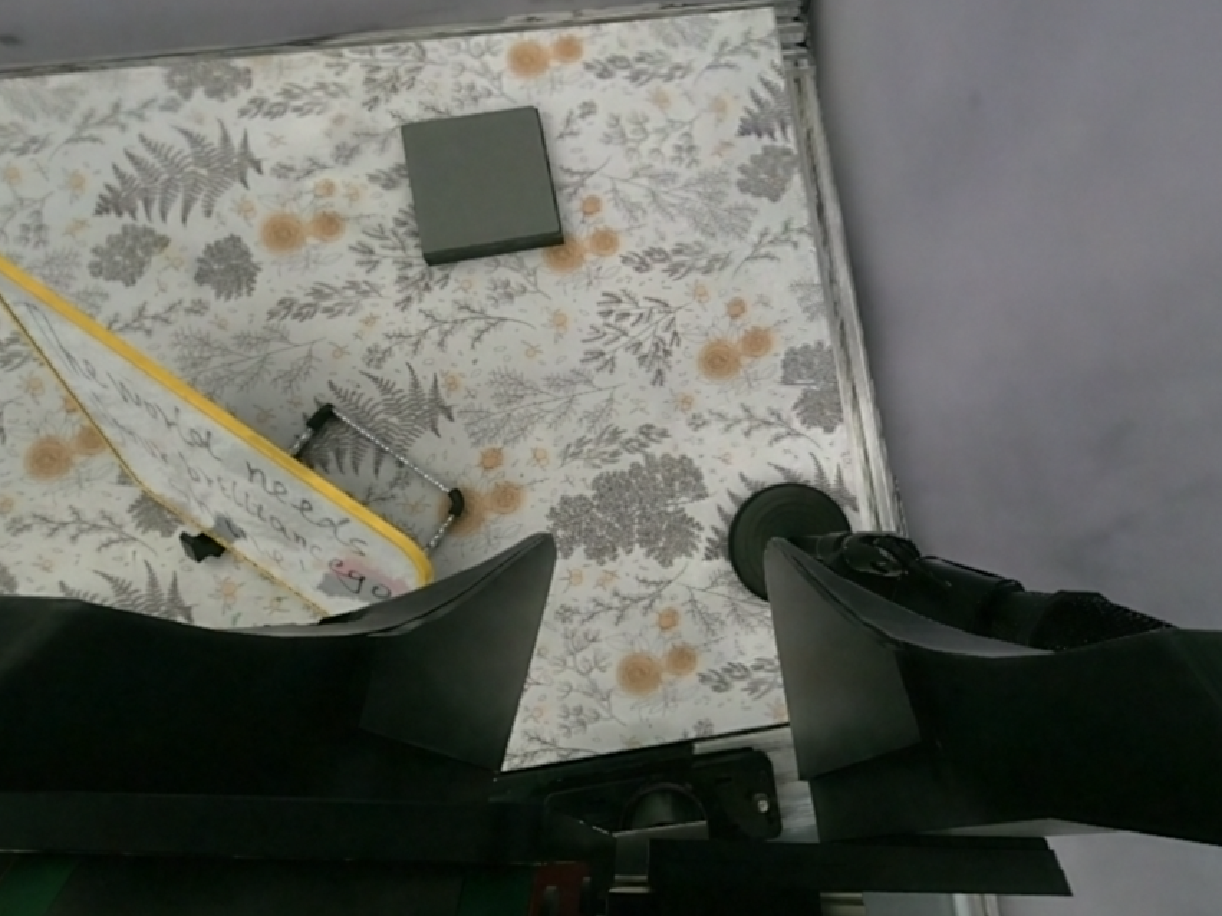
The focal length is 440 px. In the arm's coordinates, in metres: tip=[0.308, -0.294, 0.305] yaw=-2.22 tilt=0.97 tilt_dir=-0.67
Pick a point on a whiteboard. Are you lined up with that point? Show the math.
Whiteboard: at (150, 441)
Going straight down, the gripper lands at: (657, 533)
Error right in the picture ≈ -0.339 m
Error up in the picture ≈ 0.050 m
Picture right, in the arm's axes = (cos(yaw), sin(yaw)) = (cos(-2.22), sin(-2.22)) = (-0.605, -0.797)
Picture up, in the arm's axes = (-sin(yaw), cos(yaw)) = (0.797, -0.605)
Move = error right * picture right + error up * picture up = -0.339 * (-0.605, -0.797) + 0.050 * (0.797, -0.605) = (0.245, 0.240) m
Goal = tip + move = (0.308, -0.294) + (0.245, 0.240) = (0.553, -0.054) m
Length of the move = sqrt(0.245^2 + 0.240^2) = 0.343 m
Lined up (within 0.02 m)? 0.343 >= 0.02, so no
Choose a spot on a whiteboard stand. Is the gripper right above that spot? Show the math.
Whiteboard stand: at (316, 424)
Going straight down, the gripper lands at: (657, 533)
Error right in the picture ≈ -0.310 m
Error up in the picture ≈ 0.089 m
Picture right, in the arm's axes = (cos(yaw), sin(yaw)) = (cos(-2.22), sin(-2.22)) = (-0.605, -0.797)
Picture up, in the arm's axes = (-sin(yaw), cos(yaw)) = (0.797, -0.605)
Move = error right * picture right + error up * picture up = -0.310 * (-0.605, -0.797) + 0.089 * (0.797, -0.605) = (0.258, 0.193) m
Goal = tip + move = (0.308, -0.294) + (0.258, 0.193) = (0.566, -0.101) m
Length of the move = sqrt(0.258^2 + 0.193^2) = 0.322 m
Lined up (within 0.02 m)? 0.322 >= 0.02, so no
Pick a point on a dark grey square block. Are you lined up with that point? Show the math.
Dark grey square block: at (474, 188)
Going straight down, the gripper lands at: (657, 533)
Error right in the picture ≈ -0.179 m
Error up in the picture ≈ 0.314 m
Picture right, in the arm's axes = (cos(yaw), sin(yaw)) = (cos(-2.22), sin(-2.22)) = (-0.605, -0.797)
Picture up, in the arm's axes = (-sin(yaw), cos(yaw)) = (0.797, -0.605)
Move = error right * picture right + error up * picture up = -0.179 * (-0.605, -0.797) + 0.314 * (0.797, -0.605) = (0.359, -0.047) m
Goal = tip + move = (0.308, -0.294) + (0.359, -0.047) = (0.667, -0.341) m
Length of the move = sqrt(0.359^2 + (-0.047)^2) = 0.362 m
Lined up (within 0.02 m)? 0.362 >= 0.02, so no
